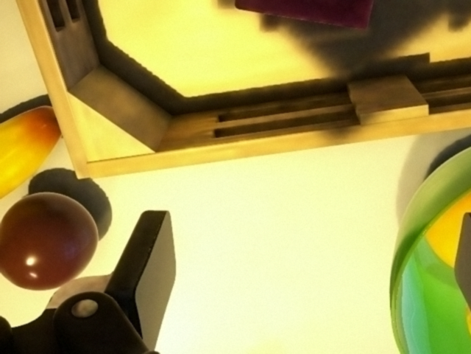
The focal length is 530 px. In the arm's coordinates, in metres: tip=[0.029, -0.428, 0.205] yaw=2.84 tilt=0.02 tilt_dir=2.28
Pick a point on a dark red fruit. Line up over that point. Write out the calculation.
Dark red fruit: at (51, 241)
Spot straight below the gripper: (295, 86)
Offset right in the picture ≈ -0.126 m
Offset up in the picture ≈ -0.070 m
Picture right, in the arm's axes = (cos(yaw), sin(yaw)) = (cos(2.84), sin(2.84)) = (-0.955, 0.297)
Picture up, in the arm's axes = (-sin(yaw), cos(yaw)) = (-0.297, -0.955)
Move = offset right × picture right + offset up × picture up = -0.126 × (-0.955, 0.297) + (-0.070) × (-0.297, -0.955) = (0.141, 0.029) m
Target = tip + move = (0.029, -0.428) + (0.141, 0.029) = (0.170, -0.399) m
Distance to move = √(0.141² + 0.029²) = 0.144 m
Lined up to begin with (within 0.02 m)? 0.144 ≥ 0.02, so no
